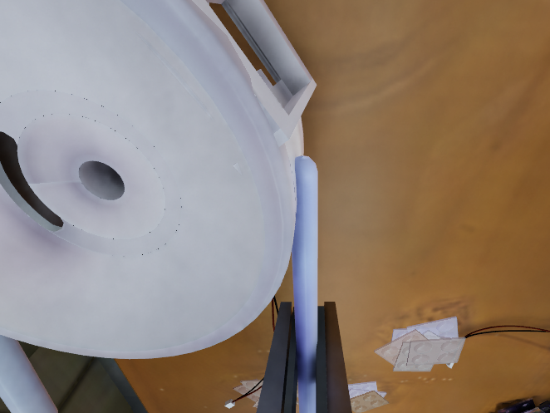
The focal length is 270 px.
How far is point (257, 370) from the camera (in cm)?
23.4
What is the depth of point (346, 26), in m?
0.102
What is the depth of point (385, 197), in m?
0.142
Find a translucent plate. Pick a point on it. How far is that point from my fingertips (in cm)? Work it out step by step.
Where the fingertips would meet: pixel (308, 318), depth ≈ 10.4 cm
Translucent plate: pixel (444, 349), depth ≈ 17.8 cm
Ahead = object depth - fingertip depth = 17.8 - 10.4 = 7.4 cm
Right of the fingertips ≈ 8.8 cm
Down from the fingertips ≈ 4.4 cm
Straight-line distance = √(ahead² + right² + down²) = √(7.4² + 8.8² + 4.4²) = 12.3 cm
